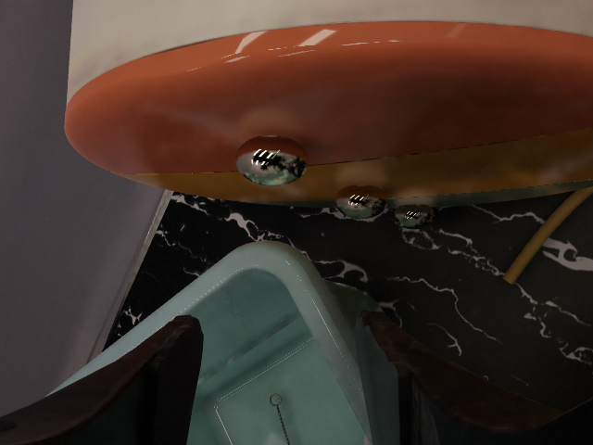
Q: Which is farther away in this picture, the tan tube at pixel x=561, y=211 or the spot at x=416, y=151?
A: the tan tube at pixel x=561, y=211
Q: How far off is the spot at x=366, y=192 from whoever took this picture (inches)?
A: 8.6in
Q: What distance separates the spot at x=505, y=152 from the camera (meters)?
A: 0.170m
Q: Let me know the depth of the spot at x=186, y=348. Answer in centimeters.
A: 12.9cm
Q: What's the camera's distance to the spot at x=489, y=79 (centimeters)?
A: 12.0cm
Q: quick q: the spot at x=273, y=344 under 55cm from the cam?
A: yes
